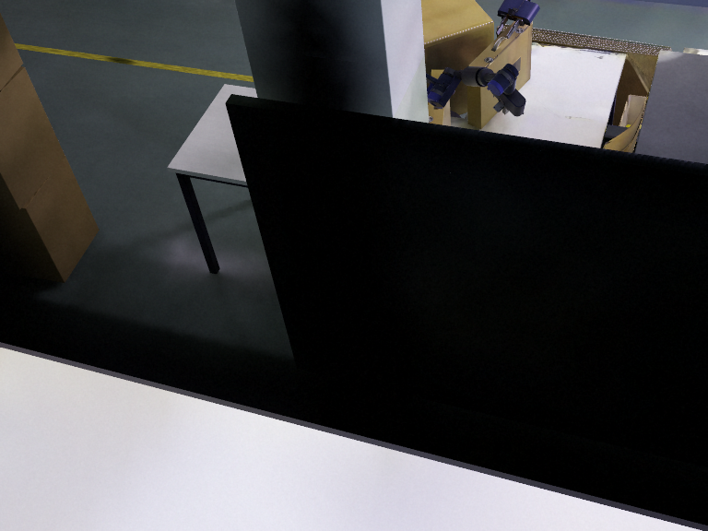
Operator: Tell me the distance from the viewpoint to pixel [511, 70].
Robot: Pixel [511, 70] lies at roughly 3.24 m from the camera.
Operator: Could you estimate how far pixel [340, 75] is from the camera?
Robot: The range from the camera to pixel [340, 75] is 2.92 m.
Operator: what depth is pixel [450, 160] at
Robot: Looking through the camera, pixel [450, 160] is about 2.96 m away.
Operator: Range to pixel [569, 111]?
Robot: Pixel [569, 111] lies at roughly 4.12 m from the camera.
